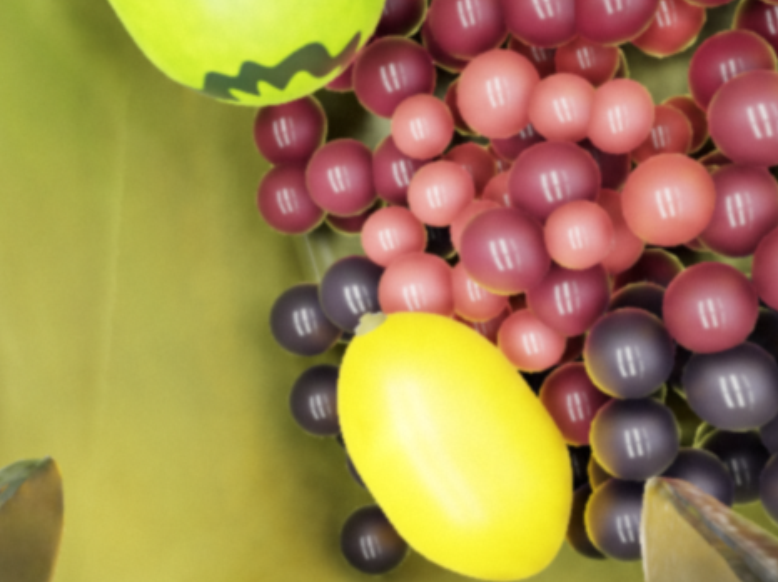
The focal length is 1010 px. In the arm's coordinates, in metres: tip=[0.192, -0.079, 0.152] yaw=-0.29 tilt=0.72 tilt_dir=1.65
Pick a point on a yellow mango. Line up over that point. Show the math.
Yellow mango: pixel (474, 427)
Spot straight below the gripper: (520, 326)
Gap right in the image ≈ -0.006 m
Gap up in the image ≈ -0.021 m
Image right, in the arm's axes = (cos(yaw), sin(yaw)) = (cos(-0.29), sin(-0.29)) = (0.958, -0.286)
Image up, in the arm's axes = (-sin(yaw), cos(yaw)) = (0.286, 0.958)
Move = gap right * image right + gap up * image up = -0.006 * (0.958, -0.286) + (-0.021) * (0.286, 0.958) = (-0.012, -0.018) m
Target = tip + move = (0.192, -0.079) + (-0.012, -0.018) = (0.180, -0.097) m
Length of the move = sqrt((-0.012)^2 + (-0.018)^2) = 0.022 m
Lined up before the move (within 0.02 m)? 0.022 >= 0.02, so no
